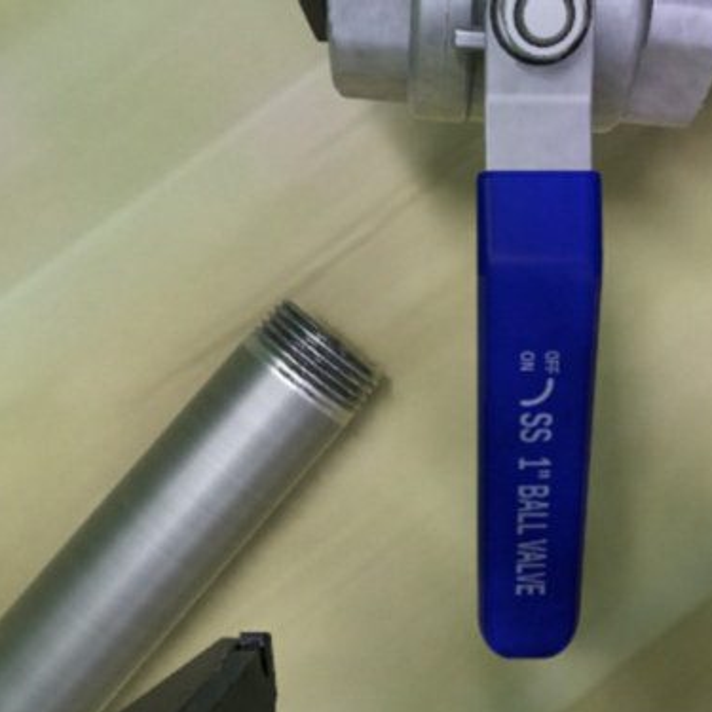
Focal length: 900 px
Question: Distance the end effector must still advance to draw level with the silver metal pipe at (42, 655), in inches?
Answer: 3in

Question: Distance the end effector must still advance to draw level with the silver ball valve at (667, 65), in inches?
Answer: 3in

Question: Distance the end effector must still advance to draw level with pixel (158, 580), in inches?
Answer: 3in

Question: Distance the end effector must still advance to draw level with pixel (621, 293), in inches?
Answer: 6in

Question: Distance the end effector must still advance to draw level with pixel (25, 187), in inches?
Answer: 7in

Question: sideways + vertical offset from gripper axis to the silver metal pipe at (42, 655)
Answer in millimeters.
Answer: 103mm left, 69mm down

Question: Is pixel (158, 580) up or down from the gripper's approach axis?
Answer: down

